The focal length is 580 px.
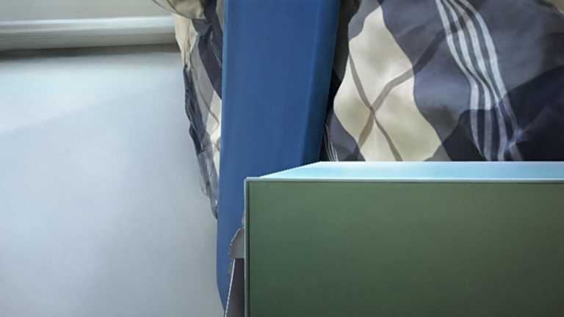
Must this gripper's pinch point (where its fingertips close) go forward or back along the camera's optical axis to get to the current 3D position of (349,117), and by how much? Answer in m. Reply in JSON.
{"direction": "forward", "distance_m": 0.504}

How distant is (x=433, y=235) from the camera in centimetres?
9.9

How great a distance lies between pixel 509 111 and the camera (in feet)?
1.324

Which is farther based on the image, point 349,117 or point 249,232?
point 349,117

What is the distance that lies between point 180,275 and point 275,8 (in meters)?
0.837

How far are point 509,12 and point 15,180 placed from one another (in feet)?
4.213

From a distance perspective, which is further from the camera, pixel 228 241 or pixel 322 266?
pixel 228 241

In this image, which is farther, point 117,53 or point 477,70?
point 117,53

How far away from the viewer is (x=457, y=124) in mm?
456

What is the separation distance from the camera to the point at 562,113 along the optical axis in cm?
35.9

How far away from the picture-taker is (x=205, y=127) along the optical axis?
1.304 meters

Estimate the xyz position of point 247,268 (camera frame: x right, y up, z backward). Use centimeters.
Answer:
(-0.6, -2.0, -10.4)

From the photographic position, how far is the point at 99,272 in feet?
4.455

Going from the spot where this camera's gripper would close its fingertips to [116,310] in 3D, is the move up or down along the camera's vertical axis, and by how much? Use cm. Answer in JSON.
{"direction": "down", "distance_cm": 31.8}

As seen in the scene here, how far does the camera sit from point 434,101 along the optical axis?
1.560ft

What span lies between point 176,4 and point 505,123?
90.5 cm

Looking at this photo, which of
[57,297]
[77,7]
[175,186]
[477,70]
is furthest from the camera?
[77,7]

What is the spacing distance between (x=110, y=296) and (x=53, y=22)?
73.4 centimetres

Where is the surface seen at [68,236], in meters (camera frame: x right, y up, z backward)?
(-0.506, -0.185, -1.374)

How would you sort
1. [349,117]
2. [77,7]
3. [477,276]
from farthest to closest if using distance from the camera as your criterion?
1. [77,7]
2. [349,117]
3. [477,276]

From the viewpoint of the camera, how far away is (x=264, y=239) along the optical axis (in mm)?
104

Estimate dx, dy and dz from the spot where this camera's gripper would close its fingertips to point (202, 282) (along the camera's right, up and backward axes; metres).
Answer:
(-0.192, -0.270, -1.271)

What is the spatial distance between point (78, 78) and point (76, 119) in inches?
4.79

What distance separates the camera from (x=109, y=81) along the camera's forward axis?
1.568 m

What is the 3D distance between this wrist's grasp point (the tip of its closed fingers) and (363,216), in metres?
0.046

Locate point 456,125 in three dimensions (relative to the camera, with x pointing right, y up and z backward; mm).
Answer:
(138, 26, -458)

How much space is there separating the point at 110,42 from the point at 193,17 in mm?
487
